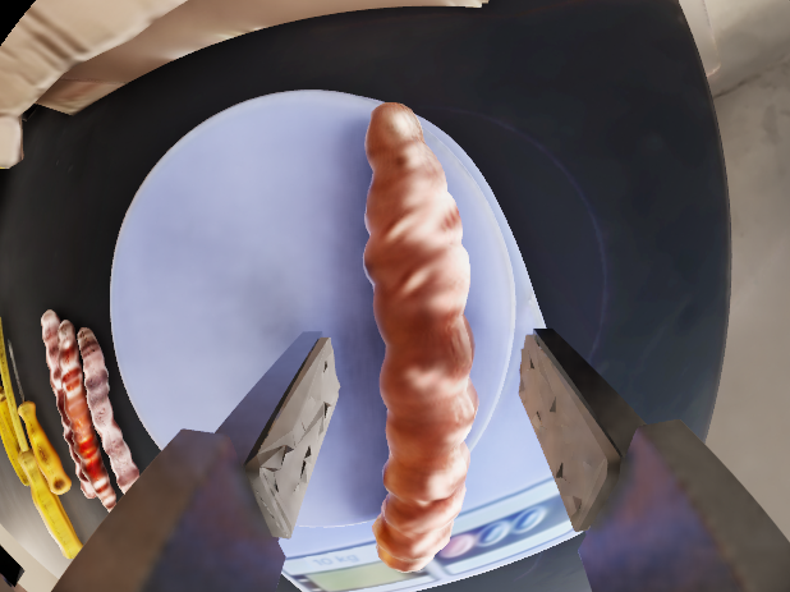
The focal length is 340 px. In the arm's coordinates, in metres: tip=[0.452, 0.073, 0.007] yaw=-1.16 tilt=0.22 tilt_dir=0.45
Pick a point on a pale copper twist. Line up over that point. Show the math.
Pale copper twist: at (100, 381)
Spot straight below the gripper: (427, 351)
Offset right in the image ≈ -0.172 m
Offset up in the image ≈ -0.027 m
Image right, in the arm's axes = (cos(yaw), sin(yaw)) = (cos(-1.16), sin(-1.16)) = (0.399, -0.917)
Image up, in the arm's axes = (-sin(yaw), cos(yaw)) = (0.917, 0.399)
Move = offset right × image right + offset up × image up = -0.172 × (0.399, -0.917) + (-0.027) × (0.917, 0.399) = (-0.093, 0.147) m
Goal = tip + move = (0.452, 0.073) + (-0.093, 0.147) = (0.359, 0.220) m
Distance to move = √((-0.093)² + 0.147²) = 0.174 m
Lined up to begin with (within 0.02 m)? 0.174 ≥ 0.02, so no
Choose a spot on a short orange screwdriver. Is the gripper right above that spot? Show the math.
Short orange screwdriver: at (56, 483)
Spot straight below the gripper: (427, 351)
Offset right in the image ≈ -0.273 m
Offset up in the image ≈ -0.113 m
Image right, in the arm's axes = (cos(yaw), sin(yaw)) = (cos(-1.16), sin(-1.16)) = (0.399, -0.917)
Image up, in the arm's axes = (-sin(yaw), cos(yaw)) = (0.917, 0.399)
Move = offset right × image right + offset up × image up = -0.273 × (0.399, -0.917) + (-0.113) × (0.917, 0.399) = (-0.213, 0.205) m
Goal = tip + move = (0.452, 0.073) + (-0.213, 0.205) = (0.239, 0.278) m
Distance to move = √((-0.213)² + 0.205²) = 0.296 m
Lined up (within 0.02 m)? 0.296 ≥ 0.02, so no
